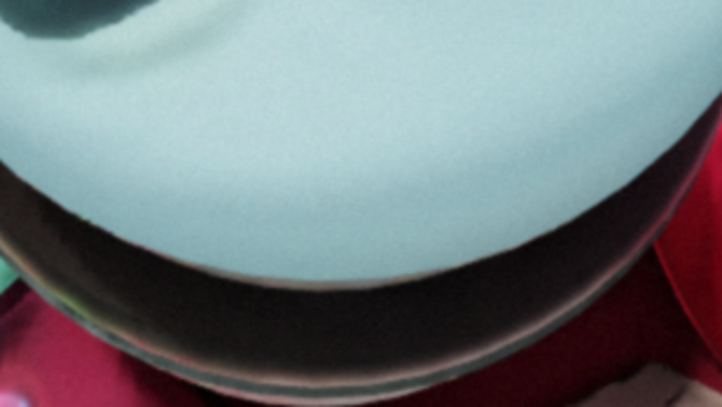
Euclidean the spot at pixel <405, 368>–the spot at pixel <265, 157> (cm): 3.6
camera depth of the spot at pixel <405, 368> (cm): 11.6
the spot at pixel <325, 328> depth beyond the spot at pixel <538, 24> (cm): 2.4
the spot at pixel <265, 157> distance to camera (cm): 8.7
the spot at pixel <307, 106> depth (cm): 8.7
depth to the spot at pixel <204, 132> (cm): 8.7
